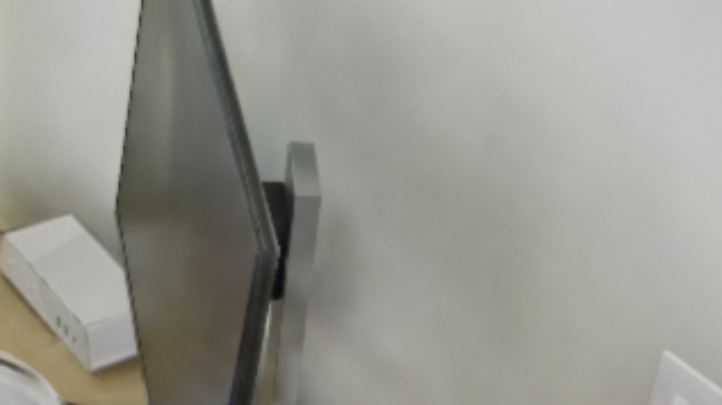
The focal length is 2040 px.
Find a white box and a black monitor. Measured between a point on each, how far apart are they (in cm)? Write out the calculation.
White box: pixel (83, 319), depth ~ 192.3 cm
Black monitor: pixel (210, 326), depth ~ 141.0 cm
Difference in the image plane ~ 15.9 cm
Depth difference = 192.3 - 141.0 = 51.3 cm
Straight-line distance = sqrt(difference in the image plane**2 + depth difference**2) = sqrt(15.9**2 + 51.3**2) = 53.7 cm
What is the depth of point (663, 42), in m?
1.411
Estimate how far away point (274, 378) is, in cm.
163.6
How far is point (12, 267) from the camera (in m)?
2.022
